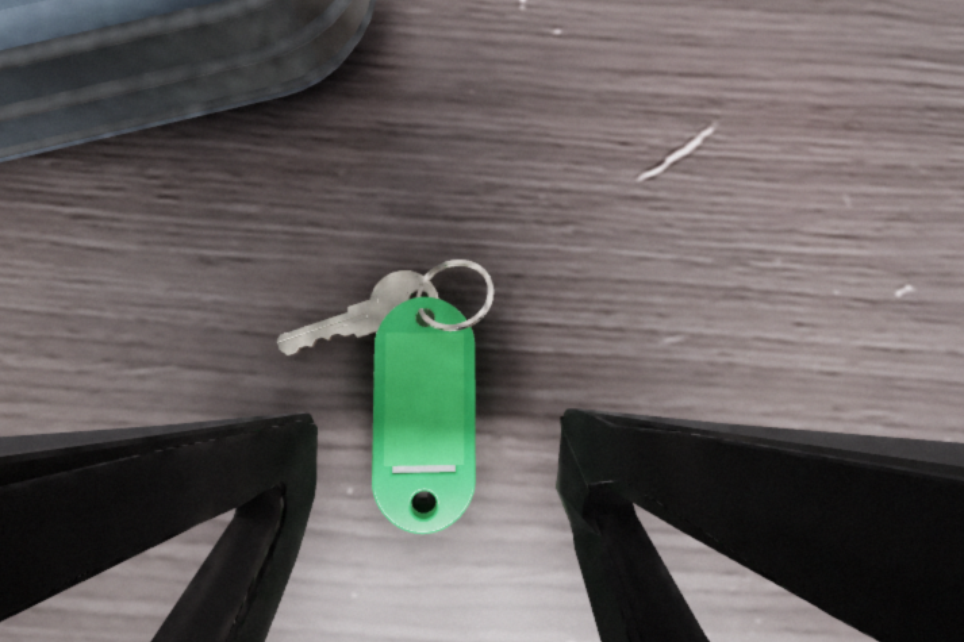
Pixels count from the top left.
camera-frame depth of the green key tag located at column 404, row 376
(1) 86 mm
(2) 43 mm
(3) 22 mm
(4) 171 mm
(1) 86 mm
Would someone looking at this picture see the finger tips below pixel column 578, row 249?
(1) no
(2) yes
(2) yes
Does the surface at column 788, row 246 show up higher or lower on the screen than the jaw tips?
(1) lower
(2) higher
(2) higher
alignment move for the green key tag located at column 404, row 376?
7 mm to the left, 10 mm up
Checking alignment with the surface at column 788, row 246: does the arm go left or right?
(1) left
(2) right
(2) right
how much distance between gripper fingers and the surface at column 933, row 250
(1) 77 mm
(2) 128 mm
(2) 128 mm
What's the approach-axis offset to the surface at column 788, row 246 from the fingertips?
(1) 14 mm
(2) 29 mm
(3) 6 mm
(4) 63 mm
(2) 29 mm
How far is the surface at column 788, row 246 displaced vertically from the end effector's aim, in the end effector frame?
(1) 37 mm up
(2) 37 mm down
(1) 37 mm up
